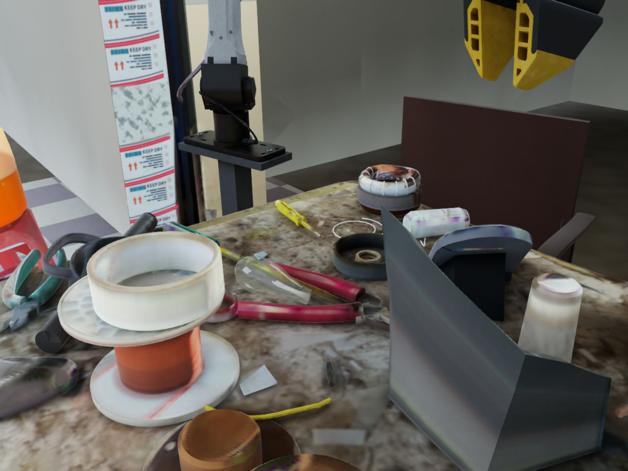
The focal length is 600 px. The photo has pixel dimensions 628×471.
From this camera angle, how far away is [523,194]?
1289 millimetres

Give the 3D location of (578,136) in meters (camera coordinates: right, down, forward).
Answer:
(0.520, -0.195, 1.176)

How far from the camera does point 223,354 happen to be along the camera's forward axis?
0.514m

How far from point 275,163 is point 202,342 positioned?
542mm

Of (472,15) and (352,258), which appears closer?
(472,15)

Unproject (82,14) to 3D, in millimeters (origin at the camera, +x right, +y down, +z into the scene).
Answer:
(-908, -864, 2342)

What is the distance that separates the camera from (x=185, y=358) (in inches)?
18.35

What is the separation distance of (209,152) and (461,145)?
588mm

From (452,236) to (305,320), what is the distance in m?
0.157

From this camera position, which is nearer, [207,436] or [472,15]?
[207,436]

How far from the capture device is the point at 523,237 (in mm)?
542

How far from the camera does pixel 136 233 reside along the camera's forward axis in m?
0.708

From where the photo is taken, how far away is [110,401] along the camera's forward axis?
0.462 m

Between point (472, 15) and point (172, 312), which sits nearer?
point (172, 312)

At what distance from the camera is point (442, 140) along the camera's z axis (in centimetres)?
136.7

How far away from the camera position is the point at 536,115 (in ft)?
3.982

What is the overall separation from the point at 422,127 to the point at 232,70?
1.846ft

